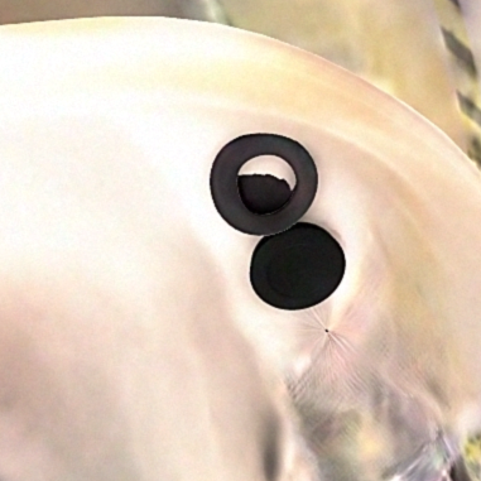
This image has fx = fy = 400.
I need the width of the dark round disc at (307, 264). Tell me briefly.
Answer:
Something like 94 mm.
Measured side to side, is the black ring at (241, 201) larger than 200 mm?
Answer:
Nope.
